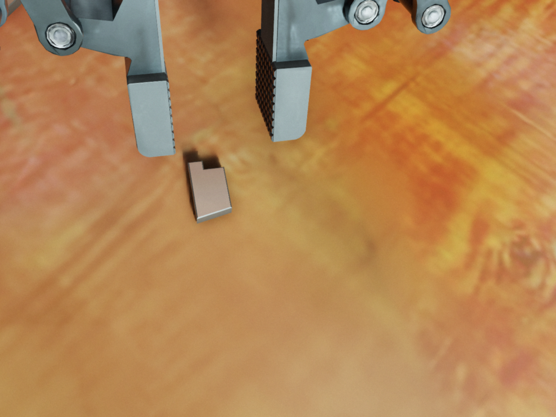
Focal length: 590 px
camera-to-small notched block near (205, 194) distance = 0.156 m
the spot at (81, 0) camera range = 0.111 m
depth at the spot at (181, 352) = 0.139 m
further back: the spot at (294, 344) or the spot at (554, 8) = the spot at (554, 8)
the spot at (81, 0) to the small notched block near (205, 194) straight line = 0.060 m
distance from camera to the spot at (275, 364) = 0.140 m
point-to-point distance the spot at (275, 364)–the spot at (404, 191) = 0.062 m
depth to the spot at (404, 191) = 0.167 m
